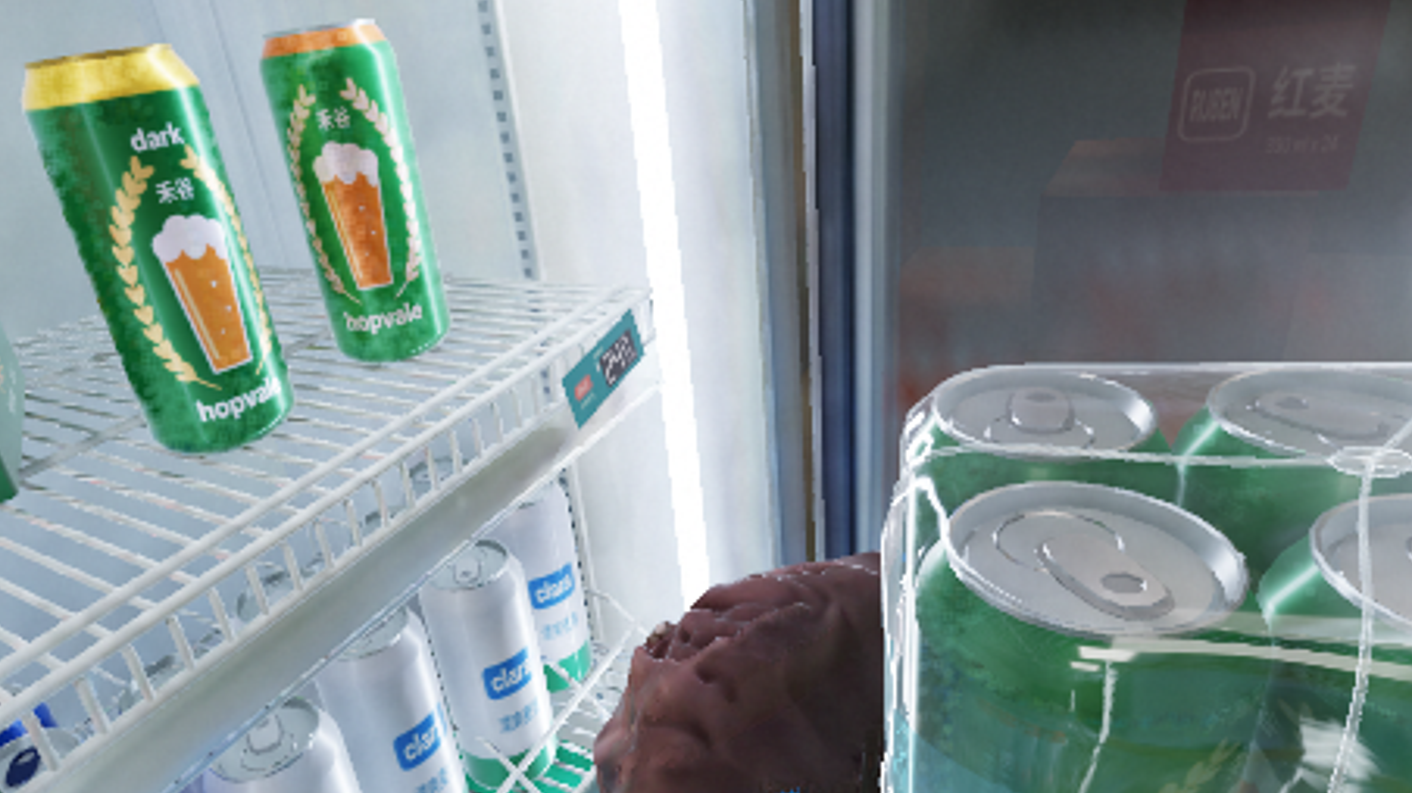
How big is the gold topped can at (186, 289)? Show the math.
Physical span ≈ 16.3 cm
Opposite edges: (93, 53), (247, 445)
Span in the image = √((247 - 93)² + (445 - 53)²) = 421 px
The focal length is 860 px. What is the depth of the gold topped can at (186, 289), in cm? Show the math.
Depth = focal length · physical span / span in the image = 860 · 16.3 / 421 = 33.3 cm
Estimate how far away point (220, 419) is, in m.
0.374
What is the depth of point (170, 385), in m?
0.364
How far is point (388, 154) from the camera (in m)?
0.423
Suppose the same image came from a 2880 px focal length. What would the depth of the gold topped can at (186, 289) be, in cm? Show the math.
Depth = focal length · physical span / span in the image = 2880 · 16.3 / 421 = 111.5 cm
